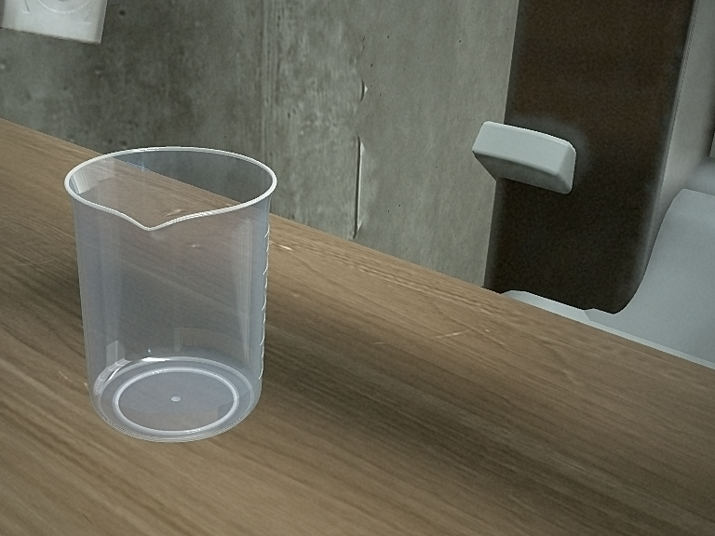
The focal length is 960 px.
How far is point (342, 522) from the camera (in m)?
0.318
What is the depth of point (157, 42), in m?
1.240
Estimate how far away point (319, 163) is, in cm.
157.0
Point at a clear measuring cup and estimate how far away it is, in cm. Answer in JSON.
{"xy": [195, 348], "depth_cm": 33.6}
